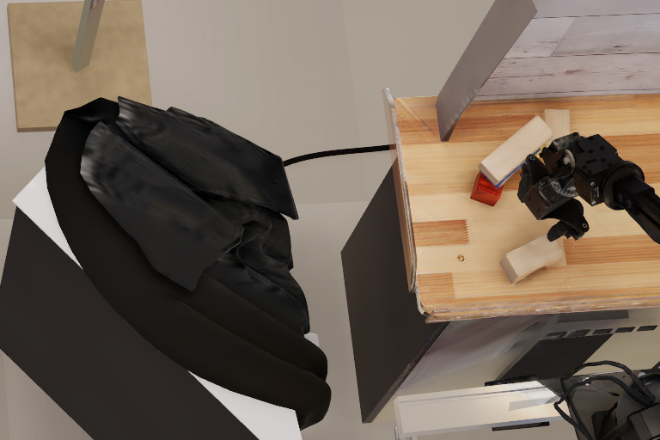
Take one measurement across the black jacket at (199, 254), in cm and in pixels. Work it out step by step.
Actual size ≈ 24.8 cm
Endpoints: (152, 345), (257, 145)
Size in the image = √((257 − 152)² + (345 − 145)²) = 226 px
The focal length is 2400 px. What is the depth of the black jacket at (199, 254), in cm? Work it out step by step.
Depth = focal length × actual size / size in the image = 2400 × 24.8 / 226 = 263.4 cm
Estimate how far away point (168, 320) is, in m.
2.56
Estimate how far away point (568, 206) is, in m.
2.53
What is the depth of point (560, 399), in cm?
247.1
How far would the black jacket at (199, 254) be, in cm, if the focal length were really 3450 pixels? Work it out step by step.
Depth = focal length × actual size / size in the image = 3450 × 24.8 / 226 = 378.6 cm
